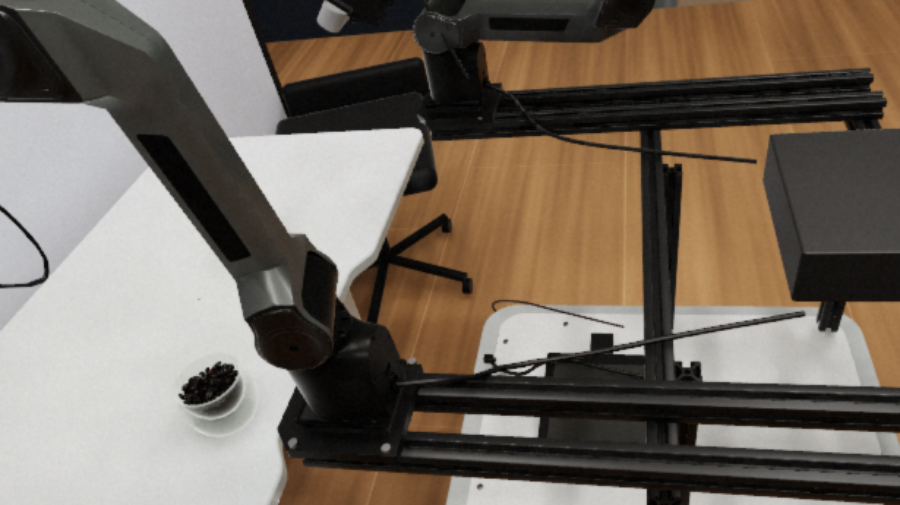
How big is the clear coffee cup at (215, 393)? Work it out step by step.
Real span ≈ 11.0 cm
Endpoints: (198, 358), (235, 433)
Span in pixels = √((235 - 198)² + (433 - 358)²) = 84 px
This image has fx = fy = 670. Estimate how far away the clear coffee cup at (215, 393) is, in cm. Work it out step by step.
Distance from the camera = focal length × real span / span in pixels = 670 × 11.0 / 84 = 87.7 cm
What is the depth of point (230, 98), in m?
1.830
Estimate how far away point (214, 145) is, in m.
0.455
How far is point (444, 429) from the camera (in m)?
1.748
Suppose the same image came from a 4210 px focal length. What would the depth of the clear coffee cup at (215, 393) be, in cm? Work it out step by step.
Distance from the camera = focal length × real span / span in pixels = 4210 × 11.0 / 84 = 551.3 cm
